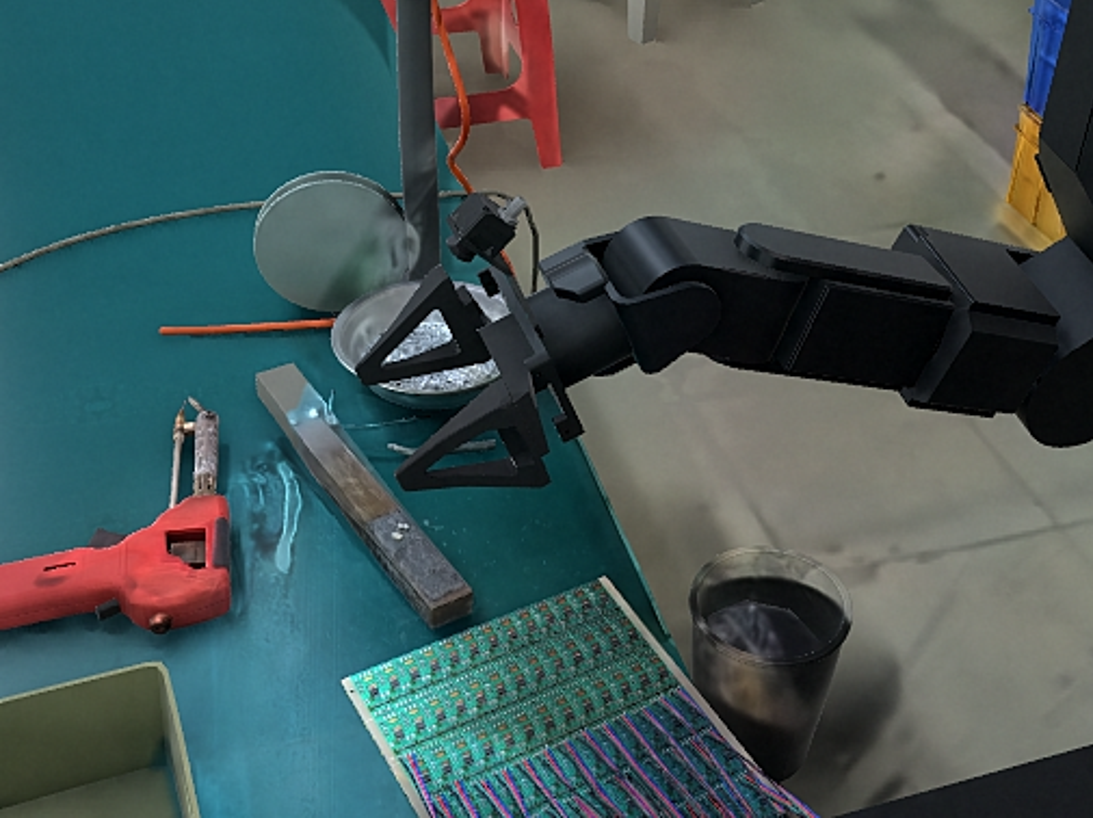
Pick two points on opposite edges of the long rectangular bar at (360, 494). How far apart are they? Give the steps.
Physical size ≈ 3.1 cm
Edge pixels: (341, 510), (382, 478)
Size in pixels = √((382 - 341)² + (510 - 478)²) = 52 px
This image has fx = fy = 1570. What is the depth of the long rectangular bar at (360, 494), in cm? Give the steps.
Depth = focal length × physical size / size in pixels = 1570 × 3.1 / 52 = 93.6 cm
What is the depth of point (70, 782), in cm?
77.9
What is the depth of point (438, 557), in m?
0.915
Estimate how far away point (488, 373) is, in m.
1.077
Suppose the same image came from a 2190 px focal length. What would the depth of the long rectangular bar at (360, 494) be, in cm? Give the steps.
Depth = focal length × physical size / size in pixels = 2190 × 3.1 / 52 = 130.6 cm
